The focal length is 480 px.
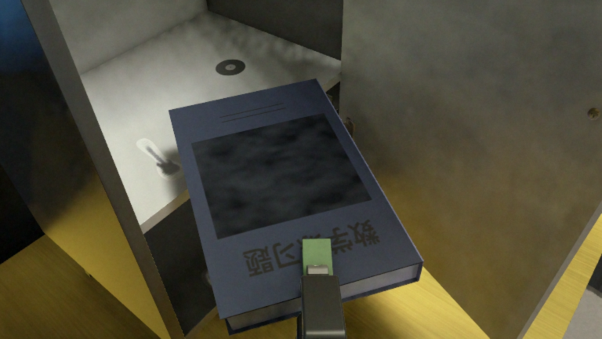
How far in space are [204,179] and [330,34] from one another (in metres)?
0.318

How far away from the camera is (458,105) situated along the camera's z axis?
1.579ft

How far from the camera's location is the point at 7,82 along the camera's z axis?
15.79 inches

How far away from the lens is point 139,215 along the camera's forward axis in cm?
48.1

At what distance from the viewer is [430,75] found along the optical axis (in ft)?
1.647

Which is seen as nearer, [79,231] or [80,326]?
[79,231]

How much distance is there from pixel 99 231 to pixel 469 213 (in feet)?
1.290

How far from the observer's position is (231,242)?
40.2 centimetres

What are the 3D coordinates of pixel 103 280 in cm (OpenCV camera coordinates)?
(-26.6, 14.9, 64.9)

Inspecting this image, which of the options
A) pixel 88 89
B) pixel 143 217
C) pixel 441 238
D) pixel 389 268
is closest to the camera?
pixel 389 268

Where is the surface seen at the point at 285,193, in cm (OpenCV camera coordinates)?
(-1.4, 2.2, 43.6)

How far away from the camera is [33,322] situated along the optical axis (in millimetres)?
766

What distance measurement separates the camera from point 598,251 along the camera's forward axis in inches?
32.92

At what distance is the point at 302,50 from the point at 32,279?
59.6cm

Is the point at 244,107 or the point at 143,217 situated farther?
the point at 244,107

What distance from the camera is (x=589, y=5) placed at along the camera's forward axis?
331 millimetres

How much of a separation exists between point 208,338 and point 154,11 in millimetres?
501
